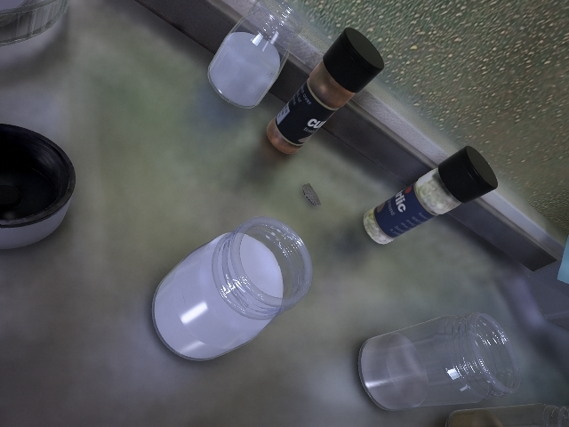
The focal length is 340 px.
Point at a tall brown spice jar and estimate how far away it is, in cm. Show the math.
Location: (314, 110)
Edges: (292, 97), (321, 126)
Size in pixels = √((321 - 292)² + (126 - 97)²) = 41 px
True size ≈ 3.5 cm
Distance = focal length · true size / size in pixels = 340 · 3.5 / 41 = 29.0 cm
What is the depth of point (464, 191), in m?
0.269
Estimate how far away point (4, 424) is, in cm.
13.4
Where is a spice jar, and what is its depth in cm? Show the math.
Location: (425, 203)
Edges: (369, 235), (446, 187)
Size in pixels = √((446 - 369)² + (235 - 187)²) = 91 px
True size ≈ 8.5 cm
Distance = focal length · true size / size in pixels = 340 · 8.5 / 91 = 31.8 cm
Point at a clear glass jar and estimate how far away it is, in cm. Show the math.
Location: (394, 361)
Edges: (359, 373), (514, 352)
Size in pixels = √((514 - 359)² + (373 - 352)²) = 156 px
True size ≈ 9.8 cm
Distance = focal length · true size / size in pixels = 340 · 9.8 / 156 = 21.4 cm
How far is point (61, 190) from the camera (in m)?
0.165
